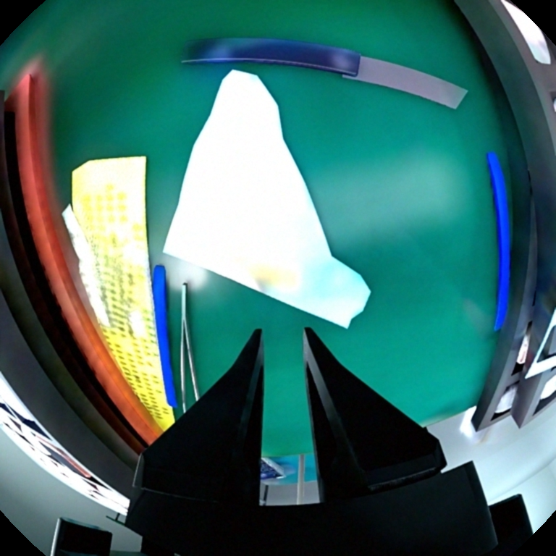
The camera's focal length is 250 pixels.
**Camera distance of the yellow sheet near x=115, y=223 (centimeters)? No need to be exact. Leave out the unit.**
13

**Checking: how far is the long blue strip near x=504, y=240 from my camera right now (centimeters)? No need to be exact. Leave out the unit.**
11

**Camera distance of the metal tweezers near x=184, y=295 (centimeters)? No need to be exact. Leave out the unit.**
14

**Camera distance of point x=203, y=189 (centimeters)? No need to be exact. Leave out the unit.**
12

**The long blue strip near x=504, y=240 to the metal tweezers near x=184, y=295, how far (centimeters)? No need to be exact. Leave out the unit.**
20

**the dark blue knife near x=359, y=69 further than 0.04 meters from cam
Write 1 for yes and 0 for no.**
1

